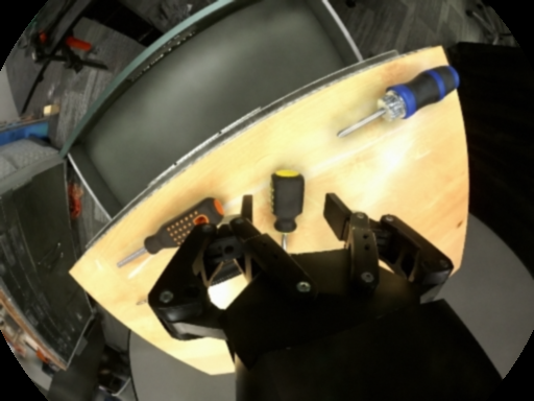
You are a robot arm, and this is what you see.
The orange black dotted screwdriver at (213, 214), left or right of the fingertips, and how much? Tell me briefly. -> My estimate is 66 millimetres left.
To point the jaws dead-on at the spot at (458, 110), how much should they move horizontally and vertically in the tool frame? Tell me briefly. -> The gripper should go 250 millimetres right and 112 millimetres up.
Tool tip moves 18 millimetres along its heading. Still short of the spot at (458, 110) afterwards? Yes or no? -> Yes
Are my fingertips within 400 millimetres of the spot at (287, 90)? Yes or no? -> Yes
